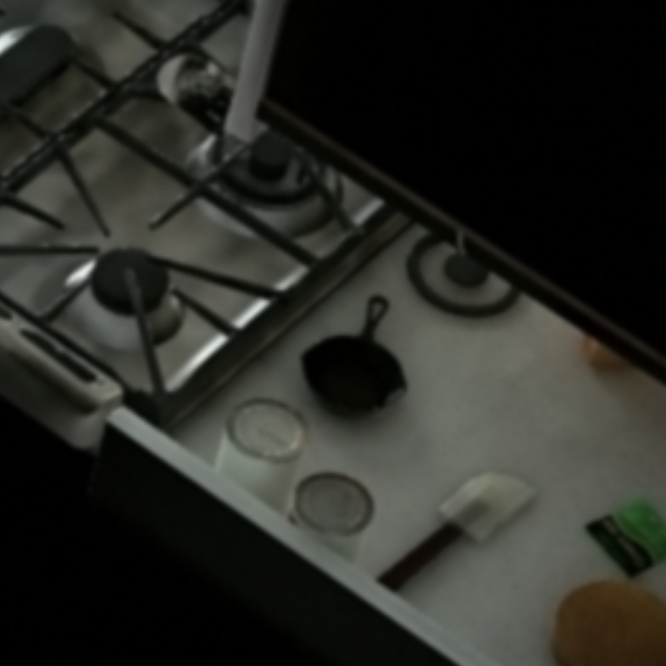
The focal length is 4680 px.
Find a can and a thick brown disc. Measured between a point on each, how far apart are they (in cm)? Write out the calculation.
Can: pixel (326, 519), depth ≈ 408.7 cm
Thick brown disc: pixel (611, 639), depth ≈ 413.2 cm
Difference across the image ≈ 27.8 cm
Depth difference = 413.2 - 408.7 = 4.5 cm
Total distance = √(difference across the image² + depth difference²) = √(27.8² + 4.5²) = 28.2 cm
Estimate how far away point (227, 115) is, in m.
3.94
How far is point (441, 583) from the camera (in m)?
4.20
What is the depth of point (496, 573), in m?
4.21
